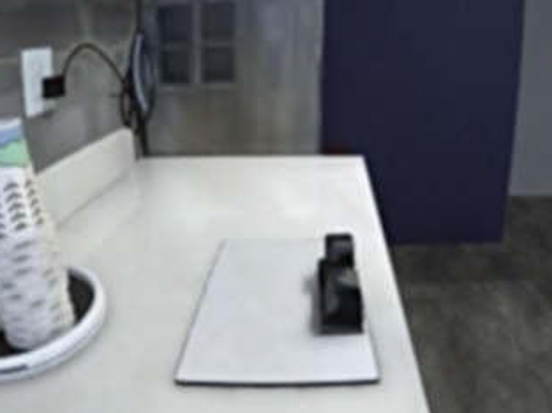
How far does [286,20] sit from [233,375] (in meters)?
0.94

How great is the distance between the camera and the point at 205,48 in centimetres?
116.2

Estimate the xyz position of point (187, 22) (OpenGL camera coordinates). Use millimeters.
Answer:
(-246, 475, -1142)

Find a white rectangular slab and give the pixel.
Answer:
(251, 300)

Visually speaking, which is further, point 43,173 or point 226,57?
point 226,57

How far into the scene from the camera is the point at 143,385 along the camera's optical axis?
16.70 inches

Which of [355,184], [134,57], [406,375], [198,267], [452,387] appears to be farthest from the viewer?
[452,387]

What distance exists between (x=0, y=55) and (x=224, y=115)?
26.37 inches

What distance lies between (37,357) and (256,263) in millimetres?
322

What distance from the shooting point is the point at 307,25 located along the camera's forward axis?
3.675ft

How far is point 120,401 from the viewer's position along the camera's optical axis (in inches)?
15.84

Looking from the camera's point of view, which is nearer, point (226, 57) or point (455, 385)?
point (226, 57)

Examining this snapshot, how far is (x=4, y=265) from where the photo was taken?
16.44 inches

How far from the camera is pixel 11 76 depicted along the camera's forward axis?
67.3cm

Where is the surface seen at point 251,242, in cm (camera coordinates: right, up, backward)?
(-3.8, -5.5, -71.0)

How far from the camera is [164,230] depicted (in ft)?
2.57

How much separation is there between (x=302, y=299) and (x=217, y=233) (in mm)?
254

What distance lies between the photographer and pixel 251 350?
0.46 metres
